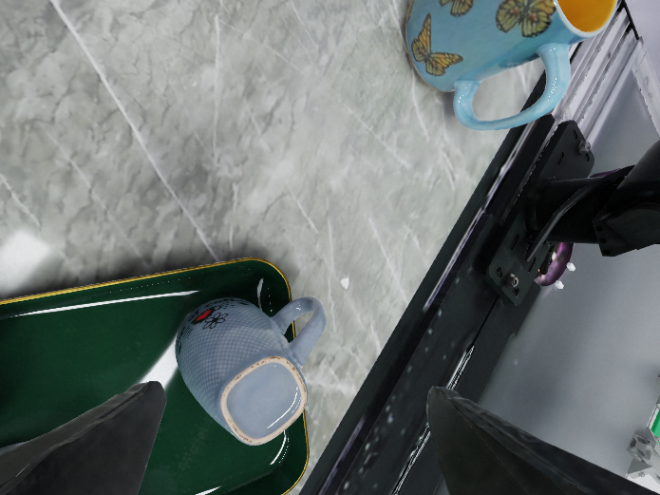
Question: Is the small grey blue mug at (229, 372) leftwards compared to the claw? Return a boolean.
Answer: true

Question: Should the TCP slide left or right to align with the blue mug at (476, 28)?
Answer: right

Question: left or right of the gripper, point (352, 395)?
Answer: right

Question: Left or right of the gripper: point (14, 72)?
Answer: left

Question: How far in the gripper's pointing direction does the small grey blue mug at (229, 372) lie beyond the fingertips in centimetres?
Answer: about 4.0 cm

Question: Tool tip moves 18 cm along its heading. Still short of the blue mug at (476, 28) afterwards? Return a boolean.
Answer: true

Question: How far apart sideways are the gripper tips and point (446, 0), and in what direction in centimetres?
Answer: right 10.9 cm

